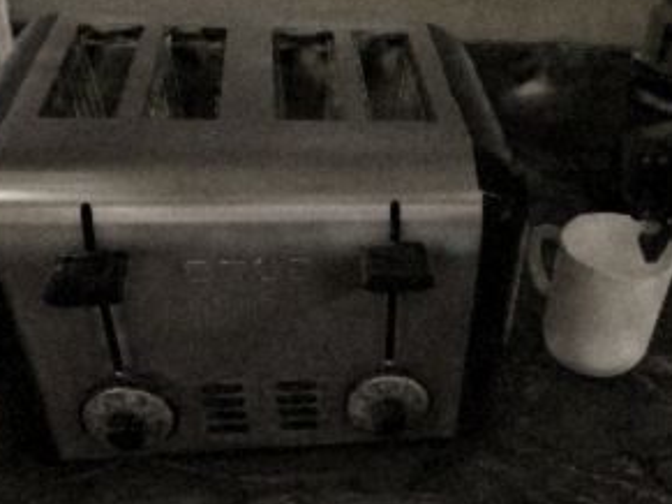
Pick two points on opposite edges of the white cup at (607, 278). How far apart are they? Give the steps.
Physical span: about 11.1 cm
Edges: (594, 212), (626, 369)
Span in pixels = sqrt((626 - 594)^2 + (369 - 212)^2) = 160 px
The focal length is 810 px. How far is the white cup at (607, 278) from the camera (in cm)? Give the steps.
Depth = focal length * physical span / span in pixels = 810 * 11.1 / 160 = 56.2 cm
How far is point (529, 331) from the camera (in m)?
0.600
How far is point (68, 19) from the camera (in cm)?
48.5
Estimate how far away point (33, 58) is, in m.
0.442
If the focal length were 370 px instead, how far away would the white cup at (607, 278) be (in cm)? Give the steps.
Depth = focal length * physical span / span in pixels = 370 * 11.1 / 160 = 25.7 cm
